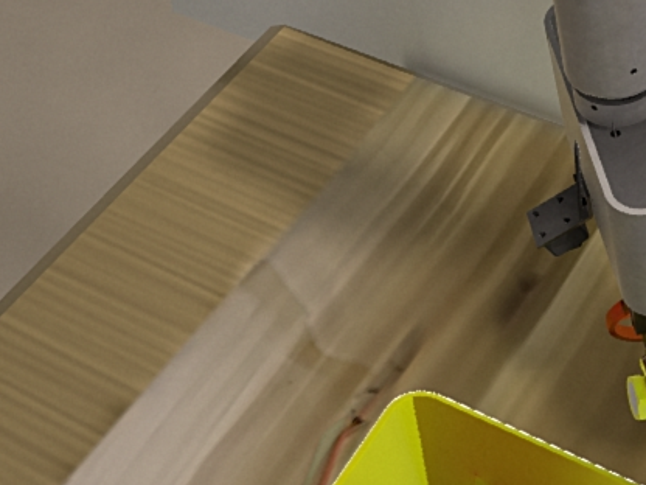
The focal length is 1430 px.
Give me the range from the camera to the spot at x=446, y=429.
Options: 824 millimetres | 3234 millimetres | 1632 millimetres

824 millimetres

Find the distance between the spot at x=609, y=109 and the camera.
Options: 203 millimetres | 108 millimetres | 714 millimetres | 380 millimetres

714 millimetres

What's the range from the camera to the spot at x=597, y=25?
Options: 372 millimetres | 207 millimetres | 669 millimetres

669 millimetres

